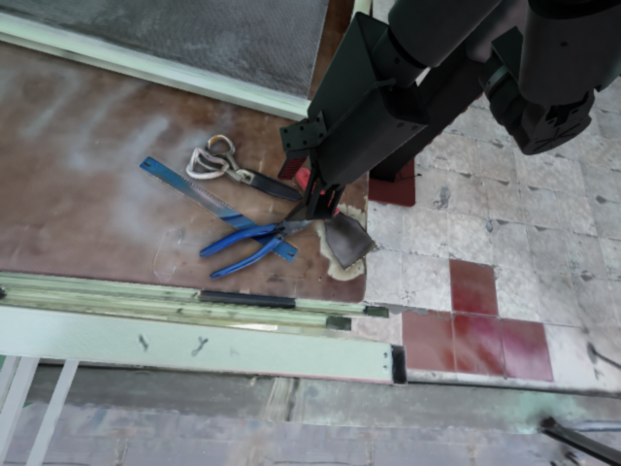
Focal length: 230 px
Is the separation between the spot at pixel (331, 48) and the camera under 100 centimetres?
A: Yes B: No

A

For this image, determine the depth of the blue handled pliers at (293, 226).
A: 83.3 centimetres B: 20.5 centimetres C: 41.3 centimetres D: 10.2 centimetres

C

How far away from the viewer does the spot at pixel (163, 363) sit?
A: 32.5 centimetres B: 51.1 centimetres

A

